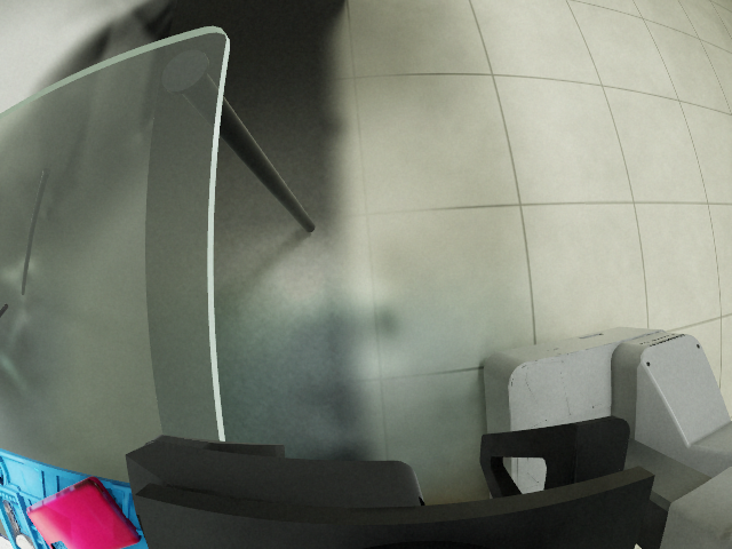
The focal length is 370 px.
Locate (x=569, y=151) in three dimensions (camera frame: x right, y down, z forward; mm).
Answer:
(648, -392, 1014)

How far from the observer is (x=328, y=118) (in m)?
1.029

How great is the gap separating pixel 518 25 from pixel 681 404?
1.287m

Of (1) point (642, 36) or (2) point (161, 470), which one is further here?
(1) point (642, 36)

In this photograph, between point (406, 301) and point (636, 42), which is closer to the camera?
point (406, 301)

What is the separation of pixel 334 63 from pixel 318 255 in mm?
624

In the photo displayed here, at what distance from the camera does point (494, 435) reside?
134 millimetres

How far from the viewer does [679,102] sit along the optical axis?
1030 millimetres

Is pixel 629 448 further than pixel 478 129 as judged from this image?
No

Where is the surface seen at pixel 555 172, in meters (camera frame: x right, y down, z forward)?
(0.584, -0.316, 1.009)

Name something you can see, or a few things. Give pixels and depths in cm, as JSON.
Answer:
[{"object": "crimson phone back cover", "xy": [84, 523], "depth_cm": 21.9}]

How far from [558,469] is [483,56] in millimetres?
1280

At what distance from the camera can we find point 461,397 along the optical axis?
3.163 feet

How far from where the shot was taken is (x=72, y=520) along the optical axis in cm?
21.9

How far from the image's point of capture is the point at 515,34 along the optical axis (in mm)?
1050

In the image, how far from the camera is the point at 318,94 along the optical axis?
40.81 inches

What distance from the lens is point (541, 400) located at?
72.2 centimetres

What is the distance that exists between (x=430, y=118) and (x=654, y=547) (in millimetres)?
1156
